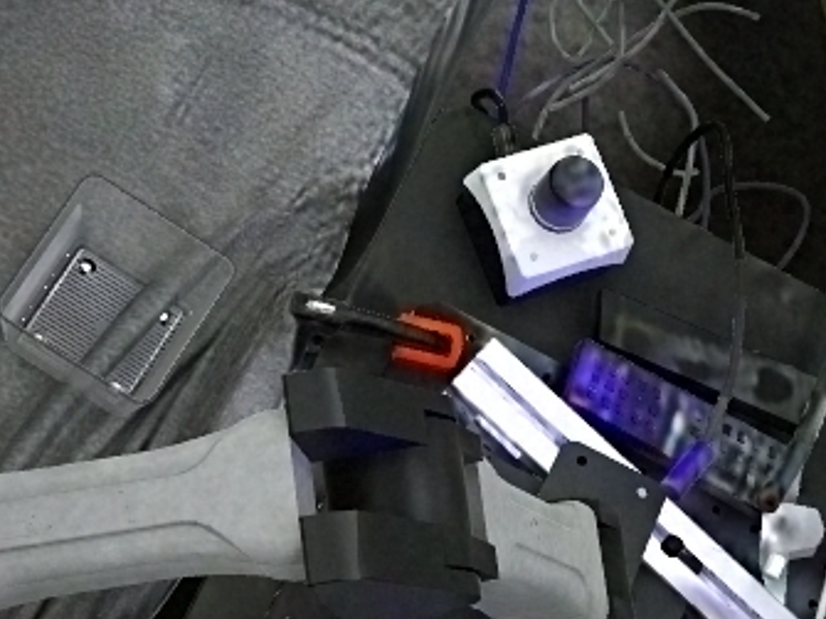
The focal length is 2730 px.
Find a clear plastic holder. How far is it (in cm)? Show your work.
Location: (139, 230)
Opposite edges: (56, 379), (164, 214)
Size in the image = sqrt((164 - 56)^2 + (379 - 214)^2) = 197 px
Actual size ≈ 11.2 cm
Distance from the camera = focal length * actual size / size in the image = 2730 * 11.2 / 197 = 155.2 cm
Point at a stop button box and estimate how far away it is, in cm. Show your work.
Location: (583, 230)
Opposite edges: (505, 123), (570, 286)
Size in the image = sqrt((570 - 505)^2 + (286 - 123)^2) = 175 px
Actual size ≈ 10.7 cm
Distance from the camera = focal length * actual size / size in the image = 2730 * 10.7 / 175 = 166.9 cm
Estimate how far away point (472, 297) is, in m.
1.657
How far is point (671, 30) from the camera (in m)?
2.578
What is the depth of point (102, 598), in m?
1.523
